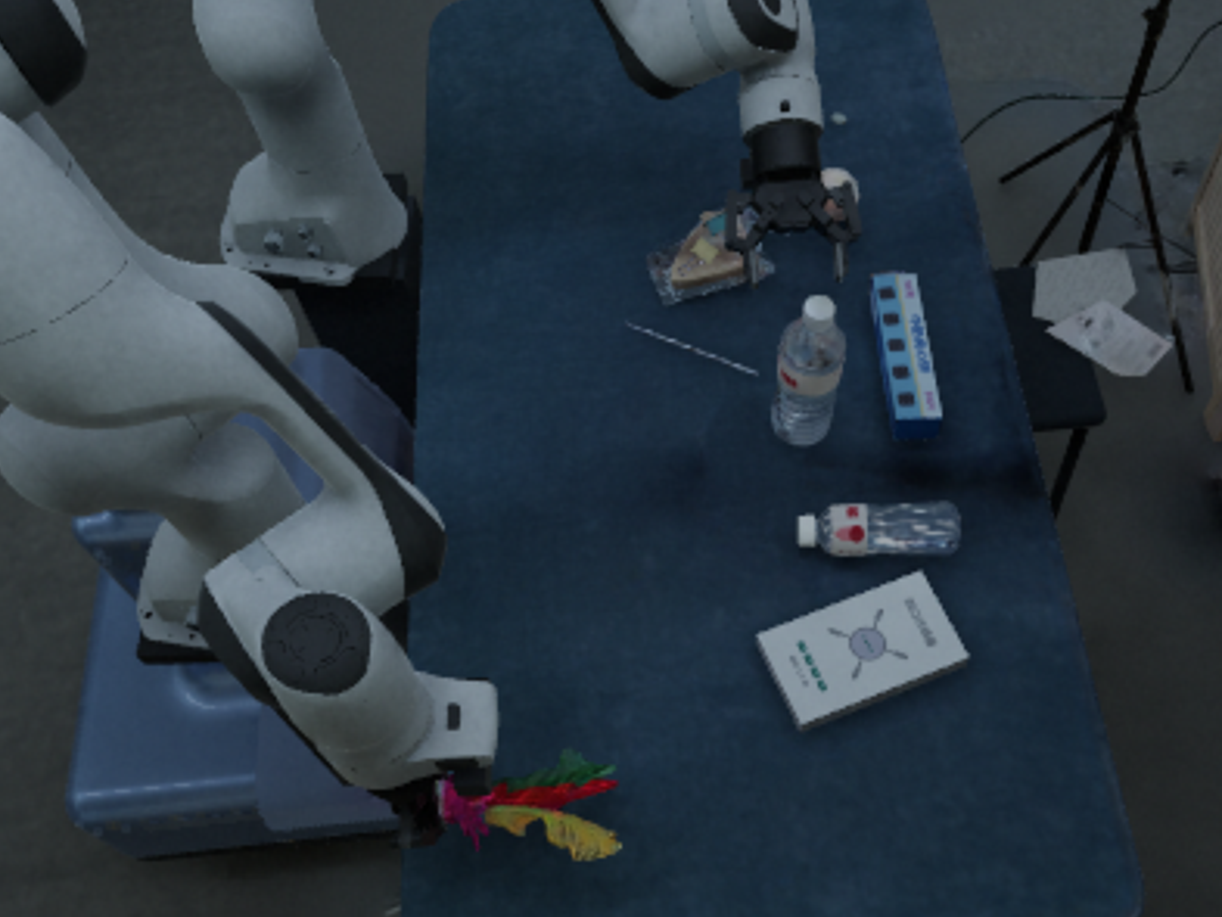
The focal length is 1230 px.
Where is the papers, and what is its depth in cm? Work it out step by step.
Pixel: (1099, 337)
Edge pixels: (1072, 314), (1153, 366)
Apparent span = √((1153 − 1072)² + (366 − 314)²) = 96 px
Real span ≈ 14.2 cm
Distance from the camera = focal length × real span ÷ apparent span = 1230 × 14.2 ÷ 96 = 181.9 cm
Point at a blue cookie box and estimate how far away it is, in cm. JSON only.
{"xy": [900, 352], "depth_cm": 142.1}
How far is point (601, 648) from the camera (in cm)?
129.3
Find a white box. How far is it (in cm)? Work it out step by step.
Pixel: (875, 654)
Edge pixels: (777, 684), (947, 615)
Apparent span = √((947 − 777)² + (684 − 615)²) = 183 px
Real span ≈ 19.4 cm
Distance from the camera = focal length × real span ÷ apparent span = 1230 × 19.4 ÷ 183 = 130.4 cm
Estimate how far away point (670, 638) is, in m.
1.30
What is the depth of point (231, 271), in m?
1.00
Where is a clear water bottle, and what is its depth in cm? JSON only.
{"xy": [822, 359], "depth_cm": 127.0}
